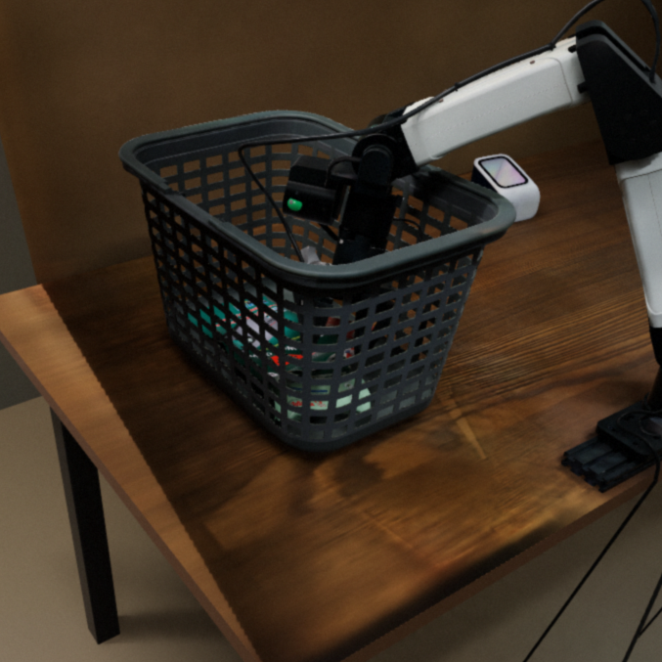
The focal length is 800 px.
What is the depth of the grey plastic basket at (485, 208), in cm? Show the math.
Real span: about 40.1 cm
Opposite edges: (144, 205), (450, 347)
Apparent span = sqrt((450 - 144)^2 + (347 - 205)^2) = 337 px
Depth = focal length * real span / apparent span = 800 * 40.1 / 337 = 95.2 cm
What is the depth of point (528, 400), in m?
1.046
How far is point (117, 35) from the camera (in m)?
1.149
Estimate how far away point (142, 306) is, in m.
1.229
